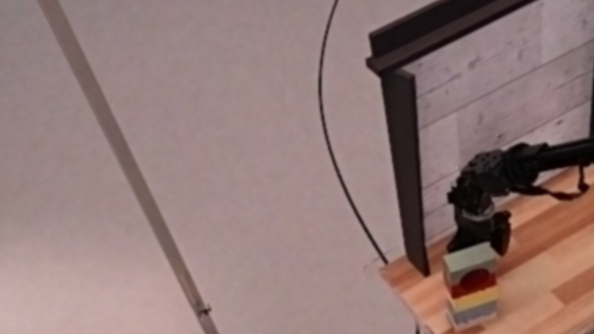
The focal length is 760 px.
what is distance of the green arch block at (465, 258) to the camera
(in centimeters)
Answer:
Approximately 94.4 centimetres
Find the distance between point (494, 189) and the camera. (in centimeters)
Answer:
Approximately 86.4 centimetres
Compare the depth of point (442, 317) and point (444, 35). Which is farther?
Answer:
Point (442, 317)
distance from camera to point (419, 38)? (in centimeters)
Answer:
Approximately 90.0 centimetres
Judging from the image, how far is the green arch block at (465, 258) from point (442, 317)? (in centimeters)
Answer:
Approximately 13.7 centimetres
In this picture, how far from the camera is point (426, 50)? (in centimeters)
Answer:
Approximately 89.0 centimetres
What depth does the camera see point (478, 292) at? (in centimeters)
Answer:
Approximately 97.5 centimetres
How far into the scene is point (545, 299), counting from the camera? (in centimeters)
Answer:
Approximately 103.0 centimetres
